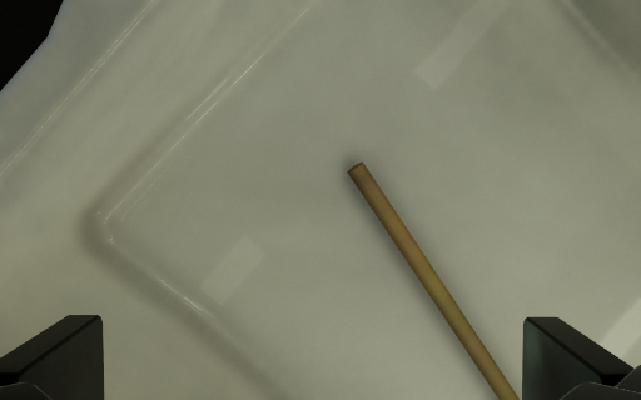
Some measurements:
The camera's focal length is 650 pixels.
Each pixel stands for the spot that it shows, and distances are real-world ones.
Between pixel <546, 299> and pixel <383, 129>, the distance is 10.7 cm.
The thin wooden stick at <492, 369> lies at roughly 28.2 cm from the camera.
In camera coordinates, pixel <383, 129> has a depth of 27.4 cm.
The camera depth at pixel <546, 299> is 29.1 cm.
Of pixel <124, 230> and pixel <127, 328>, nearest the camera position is pixel <127, 328>.
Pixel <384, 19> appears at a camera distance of 27.0 cm.
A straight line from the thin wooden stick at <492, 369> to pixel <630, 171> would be 10.9 cm long.
